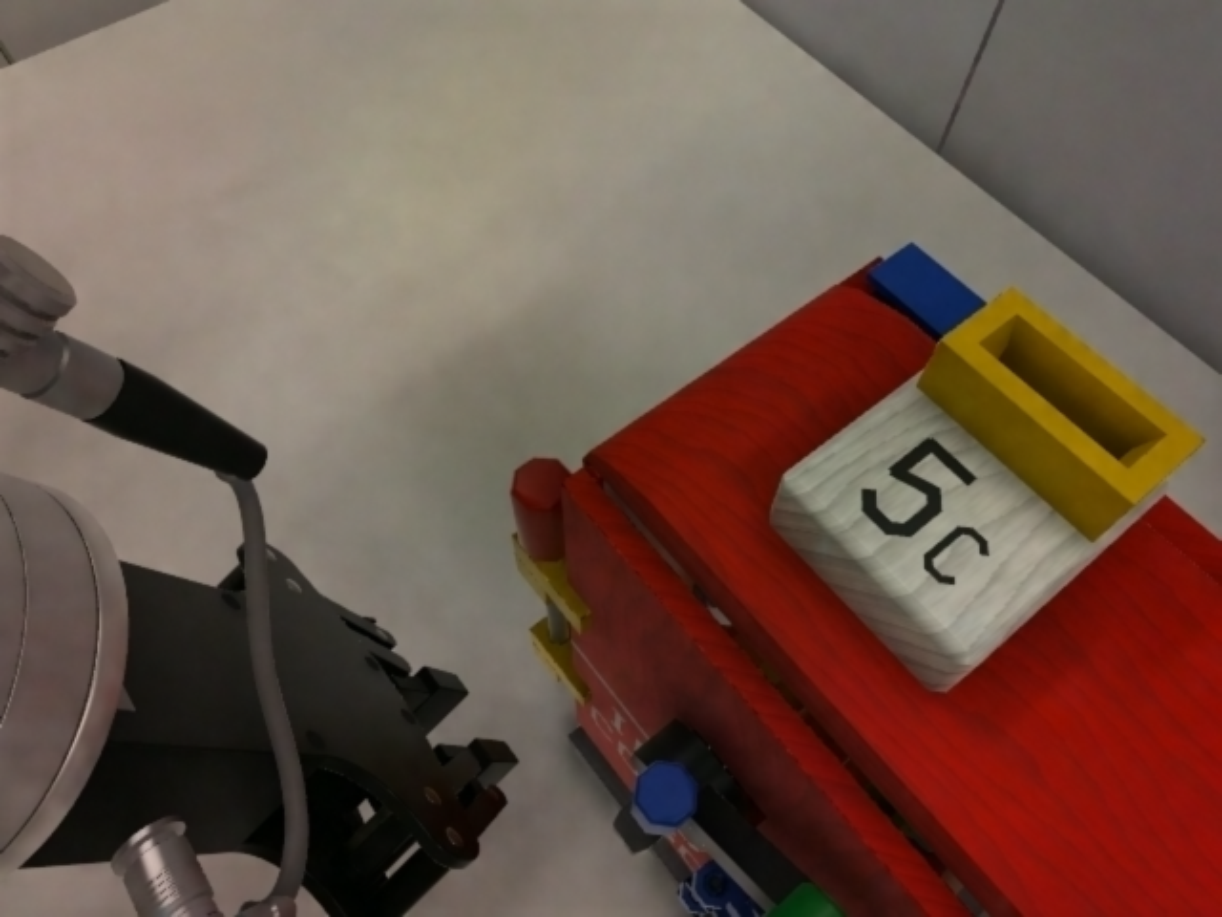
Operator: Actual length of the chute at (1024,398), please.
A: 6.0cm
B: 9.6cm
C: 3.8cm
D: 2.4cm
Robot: C
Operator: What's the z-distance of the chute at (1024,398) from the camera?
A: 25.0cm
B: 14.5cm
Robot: B
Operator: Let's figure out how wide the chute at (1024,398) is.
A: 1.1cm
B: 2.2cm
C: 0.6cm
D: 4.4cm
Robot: B
